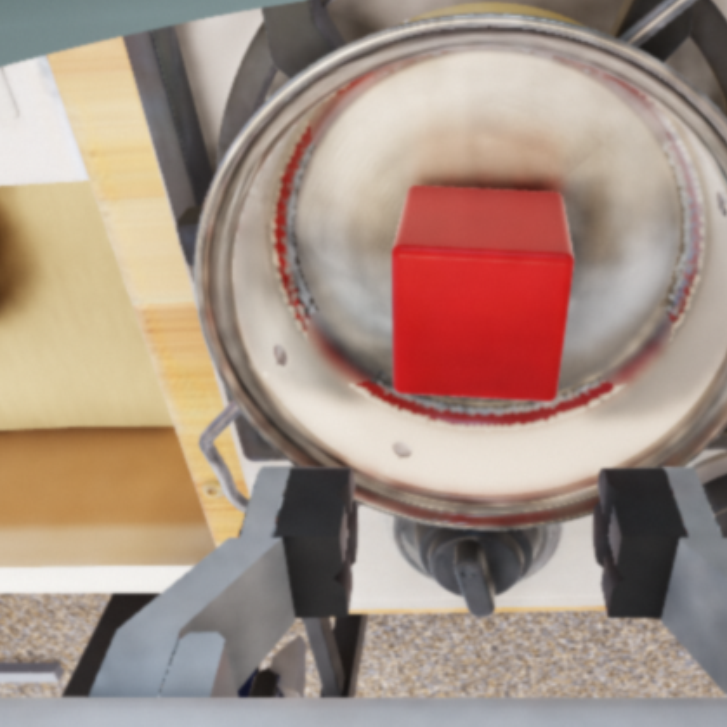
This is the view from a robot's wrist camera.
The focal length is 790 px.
claw tip to the red cube at 476,325 distance: 2.8cm
the spot at pixel 628,68 fingertip range: 7.0cm
